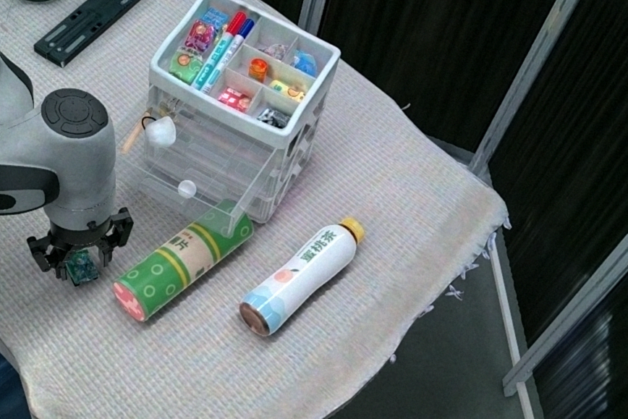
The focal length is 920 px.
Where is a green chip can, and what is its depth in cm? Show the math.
Pixel: (175, 265)
Edges: (175, 235), (204, 272)
Apparent span = sqrt((204 - 175)^2 + (272 - 235)^2) = 47 px
Actual span ≈ 6.5 cm
Distance from the camera = focal length * actual span / apparent span = 920 * 6.5 / 47 = 127.2 cm
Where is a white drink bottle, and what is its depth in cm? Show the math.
Pixel: (302, 271)
Edges: (247, 325), (350, 230)
Apparent span = sqrt((350 - 247)^2 + (325 - 230)^2) = 140 px
Actual span ≈ 20.1 cm
Distance from the camera = focal length * actual span / apparent span = 920 * 20.1 / 140 = 132.1 cm
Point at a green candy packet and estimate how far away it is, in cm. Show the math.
Pixel: (182, 59)
Edges: (172, 55), (198, 71)
Apparent span = sqrt((198 - 172)^2 + (71 - 55)^2) = 31 px
Actual span ≈ 4.3 cm
Distance from the camera = focal length * actual span / apparent span = 920 * 4.3 / 31 = 127.6 cm
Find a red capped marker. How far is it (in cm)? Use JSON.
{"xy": [212, 64], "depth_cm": 124.0}
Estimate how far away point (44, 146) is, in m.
0.964
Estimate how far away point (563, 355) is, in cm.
180.6
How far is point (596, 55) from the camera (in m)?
1.713
